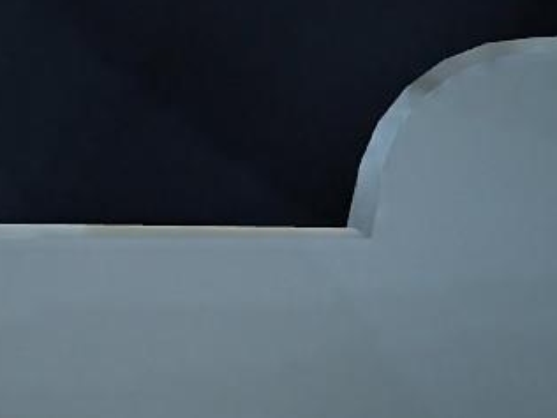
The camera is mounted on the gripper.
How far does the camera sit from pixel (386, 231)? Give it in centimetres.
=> roughly 7.6 cm
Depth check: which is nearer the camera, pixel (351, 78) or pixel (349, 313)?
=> pixel (349, 313)
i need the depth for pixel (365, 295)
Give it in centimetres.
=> roughly 7.5 cm
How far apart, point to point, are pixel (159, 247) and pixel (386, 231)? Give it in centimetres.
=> roughly 0.8 cm
